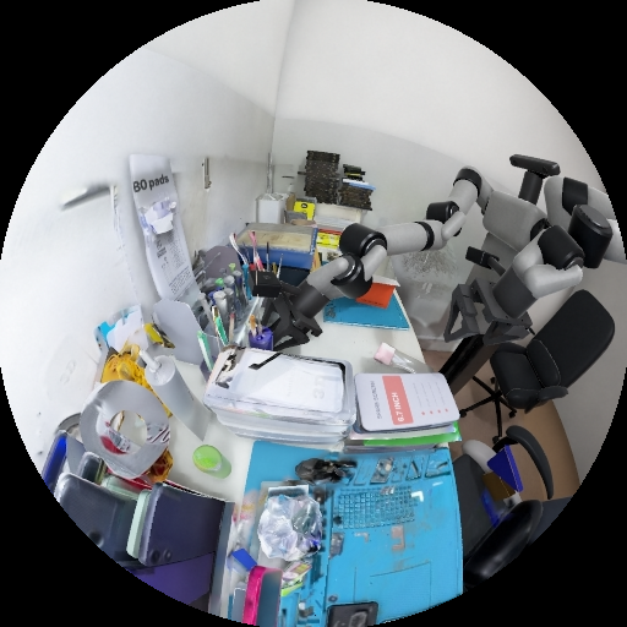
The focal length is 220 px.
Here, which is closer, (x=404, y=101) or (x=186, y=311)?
(x=186, y=311)

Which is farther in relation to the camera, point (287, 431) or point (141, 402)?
point (287, 431)

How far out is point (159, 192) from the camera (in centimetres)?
23.5

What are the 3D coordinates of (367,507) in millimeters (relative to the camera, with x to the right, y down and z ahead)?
(79, 282, 222)

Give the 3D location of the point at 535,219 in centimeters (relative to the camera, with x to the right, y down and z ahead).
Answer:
(51.3, -21.6, 28.2)

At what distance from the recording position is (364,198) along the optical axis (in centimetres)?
88.4

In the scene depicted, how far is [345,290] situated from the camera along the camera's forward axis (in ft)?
1.062

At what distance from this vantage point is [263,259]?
500 millimetres

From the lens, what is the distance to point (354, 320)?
21.43 inches

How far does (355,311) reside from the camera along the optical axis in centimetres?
57.2

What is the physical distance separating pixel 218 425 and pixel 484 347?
2.715 feet

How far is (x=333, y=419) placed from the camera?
0.230 metres

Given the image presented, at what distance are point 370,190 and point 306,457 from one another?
996 mm

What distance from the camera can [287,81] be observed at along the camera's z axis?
0.585 metres

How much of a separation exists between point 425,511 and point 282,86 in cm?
143.4

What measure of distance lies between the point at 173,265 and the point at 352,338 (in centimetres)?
39.9

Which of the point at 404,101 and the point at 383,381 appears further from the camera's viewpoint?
the point at 404,101

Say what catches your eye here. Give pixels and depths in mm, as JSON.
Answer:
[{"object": "packet", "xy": [154, 211], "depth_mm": 234}, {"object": "white rectangular panel", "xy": [249, 381], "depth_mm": 254}, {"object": "grey tape reel", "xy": [143, 457], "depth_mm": 150}]
